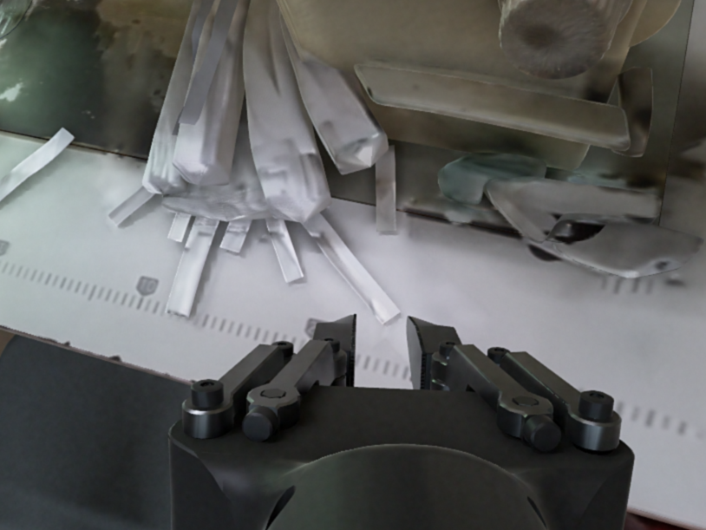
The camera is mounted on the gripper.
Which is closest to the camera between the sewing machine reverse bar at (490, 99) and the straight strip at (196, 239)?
sewing machine reverse bar
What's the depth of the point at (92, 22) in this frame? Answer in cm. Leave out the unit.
40.6
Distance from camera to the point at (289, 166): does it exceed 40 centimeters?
No.
